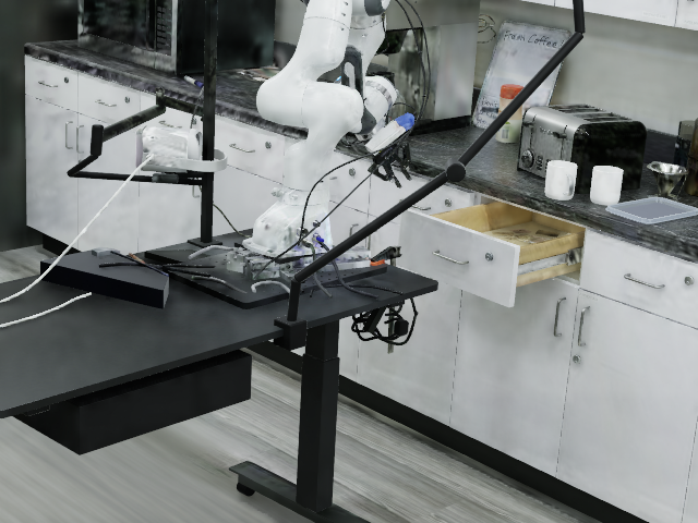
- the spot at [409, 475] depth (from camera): 390cm.
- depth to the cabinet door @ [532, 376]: 370cm.
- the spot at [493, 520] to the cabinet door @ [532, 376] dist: 41cm.
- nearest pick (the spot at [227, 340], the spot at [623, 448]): The spot at [227, 340].
